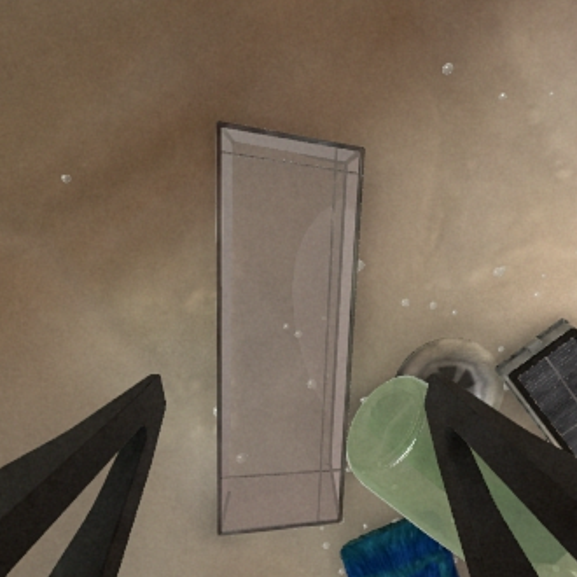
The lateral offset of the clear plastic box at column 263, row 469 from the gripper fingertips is 1.6 cm to the left.
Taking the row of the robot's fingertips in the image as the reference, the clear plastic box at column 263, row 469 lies below it.
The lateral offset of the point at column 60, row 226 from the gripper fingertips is 11.7 cm to the left.
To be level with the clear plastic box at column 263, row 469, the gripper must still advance 2.6 cm.
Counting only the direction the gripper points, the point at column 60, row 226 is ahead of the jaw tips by 8.4 cm.
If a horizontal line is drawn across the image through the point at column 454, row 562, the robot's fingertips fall above it.
